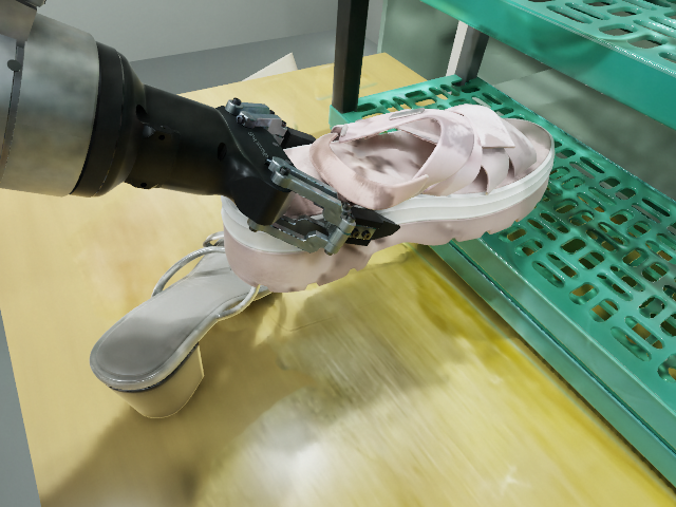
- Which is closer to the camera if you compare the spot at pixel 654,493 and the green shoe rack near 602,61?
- the green shoe rack near 602,61
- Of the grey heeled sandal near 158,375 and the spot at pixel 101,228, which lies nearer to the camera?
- the grey heeled sandal near 158,375
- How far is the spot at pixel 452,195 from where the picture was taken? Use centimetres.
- 31.4 centimeters
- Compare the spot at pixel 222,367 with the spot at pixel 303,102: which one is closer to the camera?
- the spot at pixel 222,367
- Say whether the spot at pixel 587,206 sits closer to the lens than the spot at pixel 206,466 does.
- no
